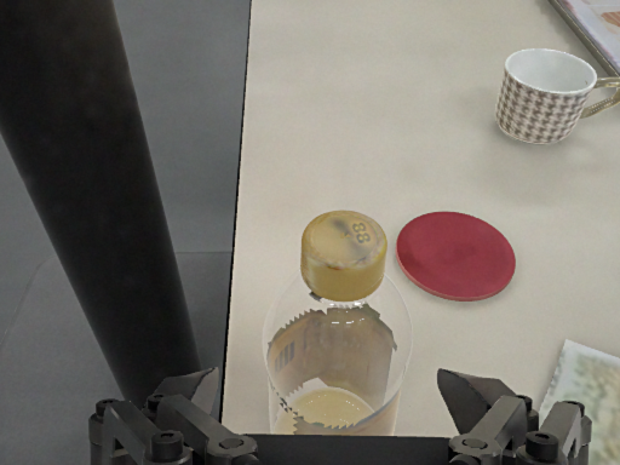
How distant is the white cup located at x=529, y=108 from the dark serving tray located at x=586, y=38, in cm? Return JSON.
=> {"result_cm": 22.0}
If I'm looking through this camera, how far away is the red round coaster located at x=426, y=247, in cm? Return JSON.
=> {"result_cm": 42.4}
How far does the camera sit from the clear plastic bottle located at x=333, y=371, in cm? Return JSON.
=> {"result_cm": 19.9}
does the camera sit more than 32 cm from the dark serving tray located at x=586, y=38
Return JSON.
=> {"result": true}
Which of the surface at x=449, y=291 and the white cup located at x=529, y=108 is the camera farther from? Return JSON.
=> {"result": "white cup located at x=529, y=108"}
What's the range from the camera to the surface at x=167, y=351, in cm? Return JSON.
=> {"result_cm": 75.9}
